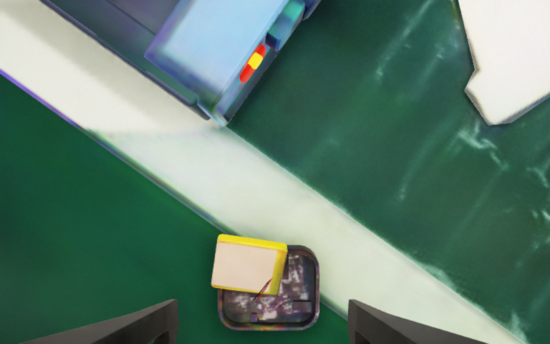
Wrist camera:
How much should the claw move across and up or down to aim at pixel x=7, y=313? Answer in inches.
5.3 to the left, 0.8 down
distance left right from fingers to pixel x=214, y=267? Answer in inches.
0.9 to the left
I need to center on pixel x=483, y=18. Shift left or right?
right
What does the arm have to do, in the gripper's frame, to bring its fingertips to the black circuit board case located at x=255, y=287? Answer in inches.
0.2 to the left, 0.1 up, 0.8 forward
Which direction, up or down in its own view, must the hand go to point right at pixel x=483, y=18?
up
From what the wrist cam shows, up or down to be dead-on pixel x=214, y=267?
up
